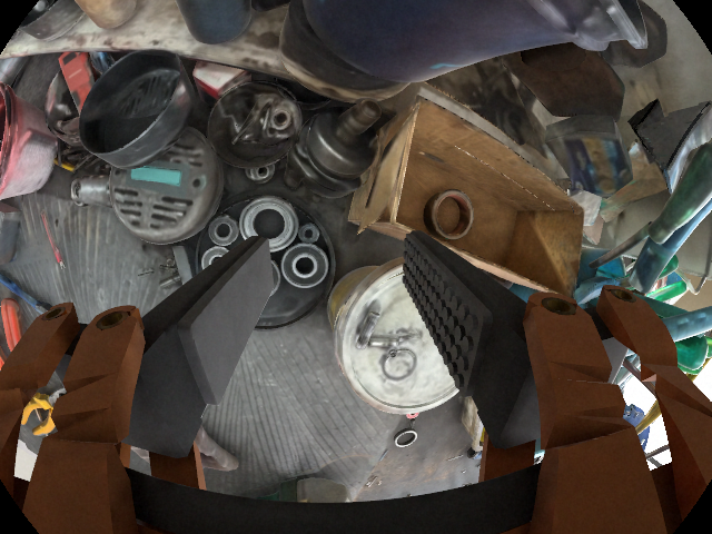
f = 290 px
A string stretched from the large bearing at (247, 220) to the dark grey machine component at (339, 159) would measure 9.1 centimeters.
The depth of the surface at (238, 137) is 19.7 centimeters.
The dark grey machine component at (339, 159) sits 19.8 centimeters from the camera.
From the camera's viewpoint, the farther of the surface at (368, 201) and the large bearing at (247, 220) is the large bearing at (247, 220).
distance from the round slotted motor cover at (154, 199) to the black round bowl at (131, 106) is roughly 9.3 centimeters
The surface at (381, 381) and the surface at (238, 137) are 20.9 centimeters apart.
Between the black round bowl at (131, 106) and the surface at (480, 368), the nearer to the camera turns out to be the surface at (480, 368).
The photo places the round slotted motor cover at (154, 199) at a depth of 17.9 centimeters.
